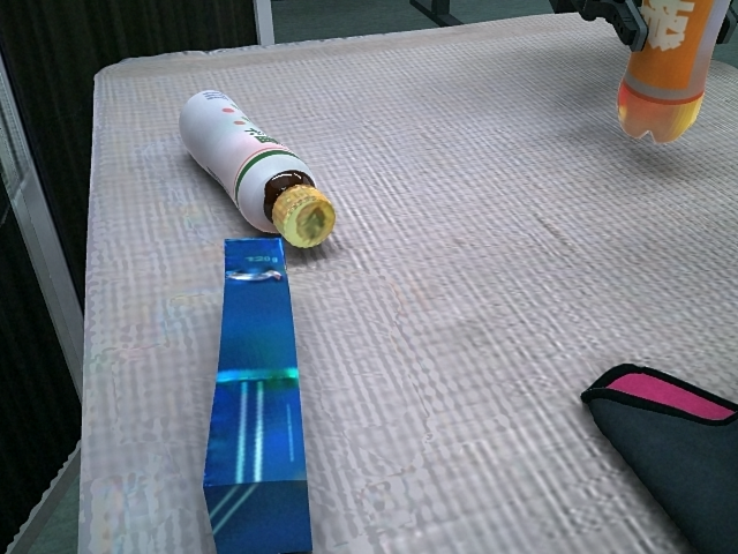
Can you tell how much farther the camera is from the orange drink bottle located at (x=660, y=98) than from the spot at pixel (x=618, y=498)?
1. 23.1 cm
2. 39.8 cm
1
Give me the range from the camera to the white bottle located at (x=224, y=144).
1. 120.9 cm
2. 59.6 cm
3. 84.8 cm
2
Is the spot at pixel (x=122, y=240) nearer than 73 cm to the camera or not?
1. Yes
2. No
1
Tell me which of the spot at pixel (x=665, y=249) and the blue box located at (x=264, y=349) is more distant from the lens.
1. the blue box located at (x=264, y=349)
2. the spot at pixel (x=665, y=249)
2
Is the distance from the camera to the spot at pixel (x=35, y=210) greater than the distance to the spot at pixel (x=521, y=95)?
1. Yes
2. No
1
What's the distance from my viewpoint to the spot at pixel (x=13, y=159)?
1. 96.6 cm
2. 53.3 cm
1
how far away is the spot at pixel (x=547, y=241) from the camera in this shot
1. 124.5 cm
2. 83.7 cm
3. 56.2 cm
3
What is the Euclidean distance between the blue box located at (x=264, y=349) and the white bottle located at (x=224, y=144)?
1. 17.1 cm
2. 26.2 cm
2
